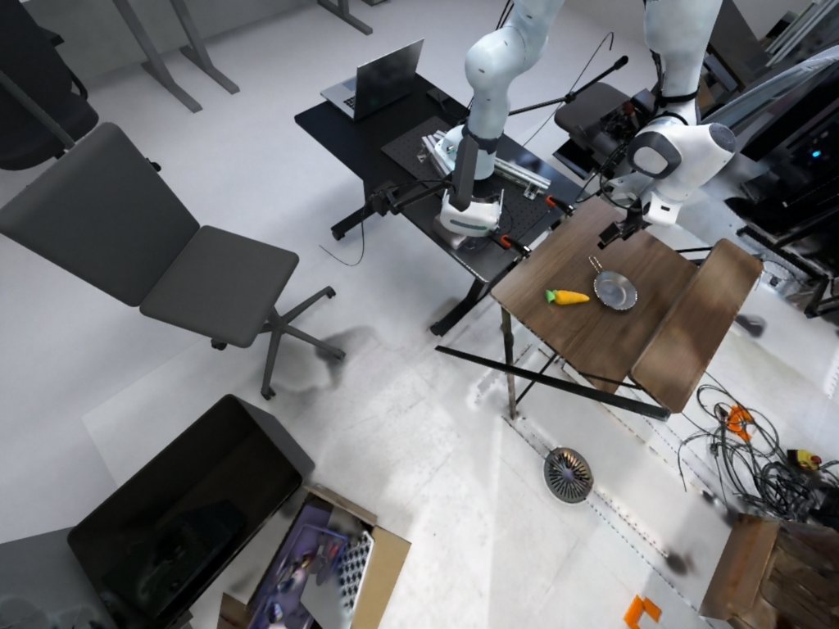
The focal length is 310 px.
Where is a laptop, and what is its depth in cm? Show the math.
Position in the image: (393, 65)
Endpoints: (333, 105), (418, 61)
Span in the image = √((418 - 333)² + (105 - 61)²) = 96 px
True span ≈ 36.8 cm
Depth = focal length × true span / span in the image = 310 × 36.8 / 96 = 118.8 cm
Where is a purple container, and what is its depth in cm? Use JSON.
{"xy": [310, 518], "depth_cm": 113.5}
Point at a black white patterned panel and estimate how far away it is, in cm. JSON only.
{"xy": [341, 585], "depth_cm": 103.6}
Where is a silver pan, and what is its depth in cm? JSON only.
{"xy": [624, 293], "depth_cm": 100.8}
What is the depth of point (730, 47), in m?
1.674
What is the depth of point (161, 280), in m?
1.136
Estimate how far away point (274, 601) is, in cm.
102.3
